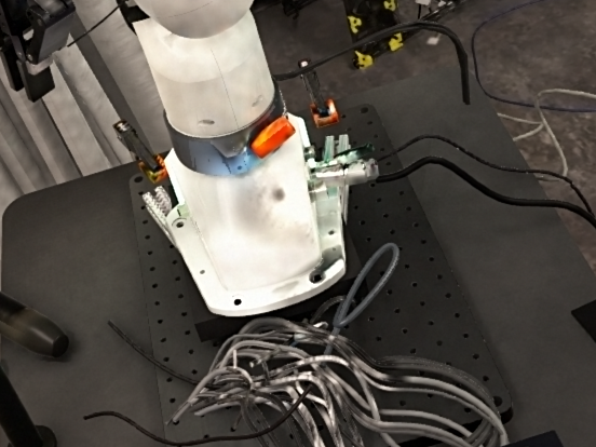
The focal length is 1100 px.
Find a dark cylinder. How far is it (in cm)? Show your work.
Location: (23, 328)
Edge pixels: (0, 334), (18, 301)
Size in the image = √((18 - 0)² + (334 - 301)²) = 38 px
Real size ≈ 3.9 cm
Distance from the camera = focal length × real size / size in the image = 1100 × 3.9 / 38 = 112.9 cm
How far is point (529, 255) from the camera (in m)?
1.092
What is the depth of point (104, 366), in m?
1.124
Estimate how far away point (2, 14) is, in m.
0.760
